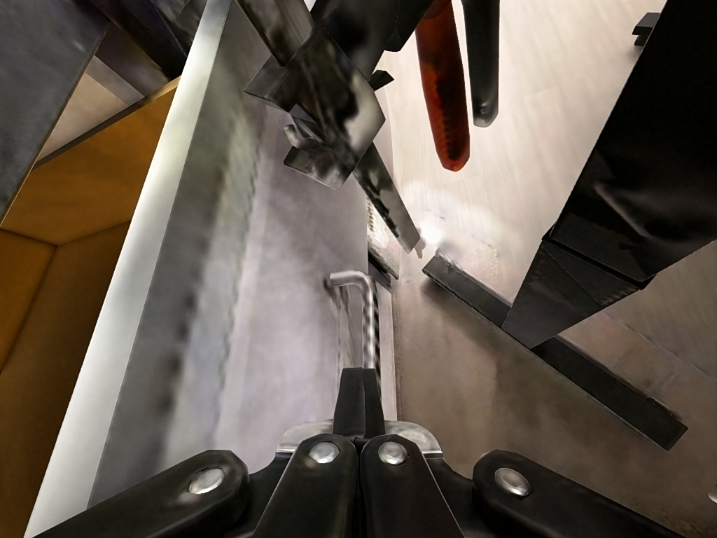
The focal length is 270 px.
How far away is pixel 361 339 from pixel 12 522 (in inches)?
14.15

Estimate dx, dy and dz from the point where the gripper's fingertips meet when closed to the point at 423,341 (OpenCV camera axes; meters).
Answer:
(0.202, 0.180, 0.728)

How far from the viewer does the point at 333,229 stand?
6.98 inches

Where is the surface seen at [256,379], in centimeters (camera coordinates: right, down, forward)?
(-3.7, 4.0, 9.7)

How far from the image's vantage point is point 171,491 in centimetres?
4.0

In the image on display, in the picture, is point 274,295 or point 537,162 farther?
point 537,162

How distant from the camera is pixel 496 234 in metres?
0.844

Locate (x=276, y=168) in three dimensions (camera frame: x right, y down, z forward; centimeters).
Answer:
(-3.9, -4.8, 12.8)

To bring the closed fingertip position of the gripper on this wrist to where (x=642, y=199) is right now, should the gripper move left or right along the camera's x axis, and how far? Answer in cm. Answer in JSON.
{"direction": "right", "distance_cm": 15.6}

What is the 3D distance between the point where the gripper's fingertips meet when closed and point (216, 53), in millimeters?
139

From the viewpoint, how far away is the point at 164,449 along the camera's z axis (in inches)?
2.60

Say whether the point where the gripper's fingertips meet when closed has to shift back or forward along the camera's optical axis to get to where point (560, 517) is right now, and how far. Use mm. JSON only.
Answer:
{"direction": "back", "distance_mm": 57}

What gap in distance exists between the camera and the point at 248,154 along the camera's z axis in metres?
0.111

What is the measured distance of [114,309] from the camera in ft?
0.233

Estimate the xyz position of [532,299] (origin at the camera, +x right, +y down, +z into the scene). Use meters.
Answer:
(0.242, 0.042, 0.370)

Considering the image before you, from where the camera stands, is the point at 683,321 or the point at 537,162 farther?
the point at 537,162

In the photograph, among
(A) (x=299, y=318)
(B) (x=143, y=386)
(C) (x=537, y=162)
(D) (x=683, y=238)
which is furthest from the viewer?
(C) (x=537, y=162)

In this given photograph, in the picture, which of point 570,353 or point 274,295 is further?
point 570,353

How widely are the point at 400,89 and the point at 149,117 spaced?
129.5 centimetres

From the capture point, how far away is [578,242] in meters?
0.213

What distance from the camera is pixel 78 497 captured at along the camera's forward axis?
5.4cm

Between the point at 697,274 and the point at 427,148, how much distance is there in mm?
838

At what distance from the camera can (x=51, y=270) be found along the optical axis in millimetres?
386

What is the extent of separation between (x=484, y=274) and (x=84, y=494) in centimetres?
88.3

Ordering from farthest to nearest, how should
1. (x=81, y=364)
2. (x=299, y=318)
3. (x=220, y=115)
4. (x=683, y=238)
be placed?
(x=81, y=364) > (x=683, y=238) > (x=299, y=318) > (x=220, y=115)

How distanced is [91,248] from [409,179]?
939mm
